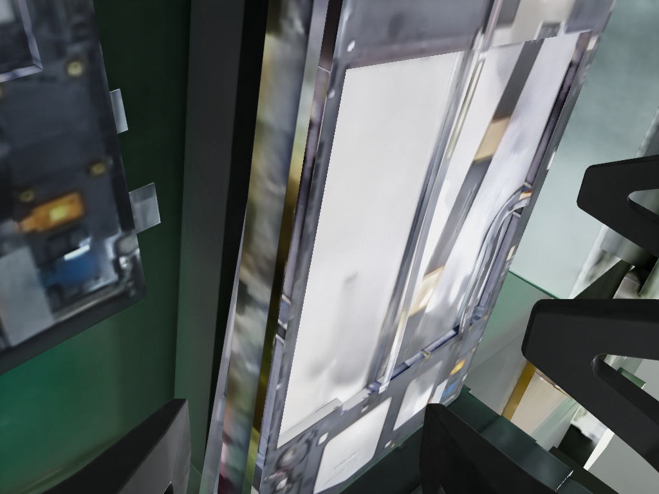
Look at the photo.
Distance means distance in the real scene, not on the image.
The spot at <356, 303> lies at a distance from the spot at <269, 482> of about 7.1 cm.
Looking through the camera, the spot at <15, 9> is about 10.2 cm away.
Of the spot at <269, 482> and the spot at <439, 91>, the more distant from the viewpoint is the spot at <269, 482>.
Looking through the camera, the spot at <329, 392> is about 22.4 cm away.
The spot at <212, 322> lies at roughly 22.0 cm from the camera.
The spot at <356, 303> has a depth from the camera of 20.4 cm.
